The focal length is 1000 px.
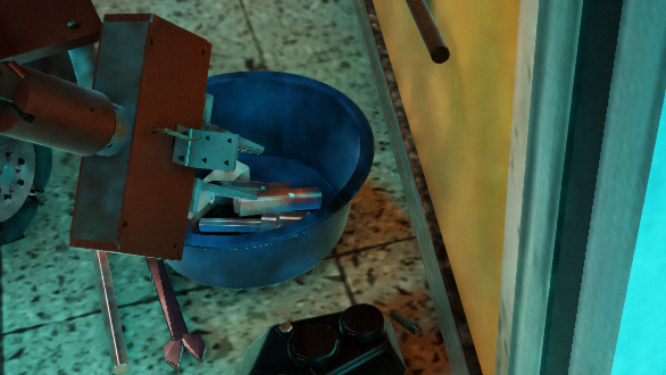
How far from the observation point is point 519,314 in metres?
0.429

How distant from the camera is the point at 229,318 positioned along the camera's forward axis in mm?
877

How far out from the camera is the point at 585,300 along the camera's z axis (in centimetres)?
34.5

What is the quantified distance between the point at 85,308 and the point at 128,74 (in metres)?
0.297

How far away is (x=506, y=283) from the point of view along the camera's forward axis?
22.85 inches

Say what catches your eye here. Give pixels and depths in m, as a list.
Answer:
- axle [102, 257]: 0.919 m
- big spanner [191, 341]: 0.853 m
- brown rod [429, 33]: 0.684 m

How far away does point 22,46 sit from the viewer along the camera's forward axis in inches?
28.84

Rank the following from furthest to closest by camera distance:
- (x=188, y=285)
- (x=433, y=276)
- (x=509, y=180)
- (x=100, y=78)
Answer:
(x=188, y=285) > (x=433, y=276) > (x=100, y=78) > (x=509, y=180)

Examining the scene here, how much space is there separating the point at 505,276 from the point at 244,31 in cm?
70.8

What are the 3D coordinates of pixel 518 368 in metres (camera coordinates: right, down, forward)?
(0.083, 0.081, 0.448)

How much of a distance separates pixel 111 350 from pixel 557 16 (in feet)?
2.008

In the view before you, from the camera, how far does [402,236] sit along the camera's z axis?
0.937 metres

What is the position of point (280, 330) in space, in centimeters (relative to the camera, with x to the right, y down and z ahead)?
(-4.2, 11.3, 79.8)

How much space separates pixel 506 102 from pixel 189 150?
0.874ft

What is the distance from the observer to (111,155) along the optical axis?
67.5 cm

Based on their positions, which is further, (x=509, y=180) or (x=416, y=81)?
(x=416, y=81)

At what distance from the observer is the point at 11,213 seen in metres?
0.933

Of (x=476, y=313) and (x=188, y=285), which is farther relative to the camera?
(x=188, y=285)
